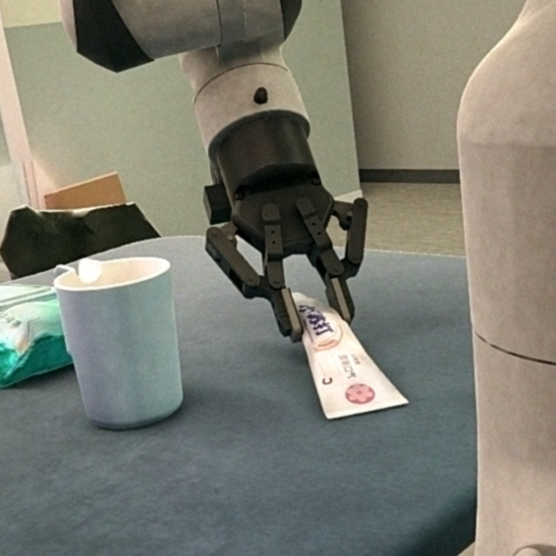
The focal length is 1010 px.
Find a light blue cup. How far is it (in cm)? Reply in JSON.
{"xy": [128, 346], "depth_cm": 66.3}
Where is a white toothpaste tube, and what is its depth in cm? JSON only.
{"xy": [349, 361], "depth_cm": 70.1}
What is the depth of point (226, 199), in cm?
86.0
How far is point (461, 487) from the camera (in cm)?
54.4
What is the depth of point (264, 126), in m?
0.79
